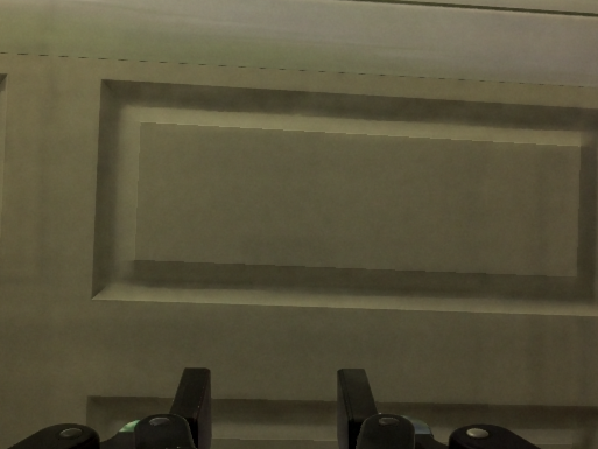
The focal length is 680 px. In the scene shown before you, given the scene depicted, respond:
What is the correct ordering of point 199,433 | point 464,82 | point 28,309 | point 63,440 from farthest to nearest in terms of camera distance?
point 464,82 → point 28,309 → point 199,433 → point 63,440

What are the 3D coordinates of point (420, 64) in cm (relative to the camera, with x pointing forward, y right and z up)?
(78.7, 13.9, 18.4)

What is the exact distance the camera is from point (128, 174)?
75.6 centimetres

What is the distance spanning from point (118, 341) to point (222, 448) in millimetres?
166

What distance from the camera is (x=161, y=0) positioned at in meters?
0.756

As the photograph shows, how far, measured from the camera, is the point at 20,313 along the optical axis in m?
0.737

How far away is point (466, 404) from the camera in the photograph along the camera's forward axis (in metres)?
0.790

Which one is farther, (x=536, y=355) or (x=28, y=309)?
(x=536, y=355)

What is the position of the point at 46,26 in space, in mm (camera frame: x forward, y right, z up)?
(742, -278, 218)

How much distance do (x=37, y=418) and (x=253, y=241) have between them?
0.995 ft

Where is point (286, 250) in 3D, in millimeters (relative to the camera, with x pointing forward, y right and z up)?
(769, -15, -29)

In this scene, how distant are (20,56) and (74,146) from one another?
0.114 meters

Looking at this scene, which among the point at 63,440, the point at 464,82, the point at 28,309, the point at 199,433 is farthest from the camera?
the point at 464,82

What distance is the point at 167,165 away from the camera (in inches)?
29.77

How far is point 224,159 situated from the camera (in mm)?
763

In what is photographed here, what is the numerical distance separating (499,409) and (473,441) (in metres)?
0.707

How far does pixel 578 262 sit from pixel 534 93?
0.670ft

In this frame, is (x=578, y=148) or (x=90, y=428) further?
(x=578, y=148)

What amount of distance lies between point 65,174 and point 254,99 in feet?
0.739

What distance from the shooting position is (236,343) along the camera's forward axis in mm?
761

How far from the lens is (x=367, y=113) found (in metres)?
0.789

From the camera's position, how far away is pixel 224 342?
760 millimetres

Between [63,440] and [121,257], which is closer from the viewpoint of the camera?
[63,440]
